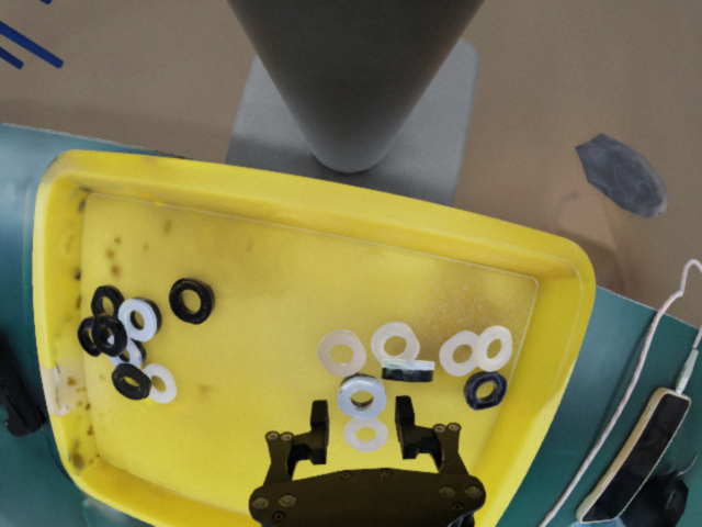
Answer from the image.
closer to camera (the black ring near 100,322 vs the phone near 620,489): The black ring
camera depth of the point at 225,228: 6.9 inches
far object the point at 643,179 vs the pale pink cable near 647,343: The point at 643,179
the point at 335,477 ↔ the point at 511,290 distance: 5.4 inches
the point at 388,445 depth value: 7.7 inches
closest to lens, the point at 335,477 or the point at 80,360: The point at 335,477
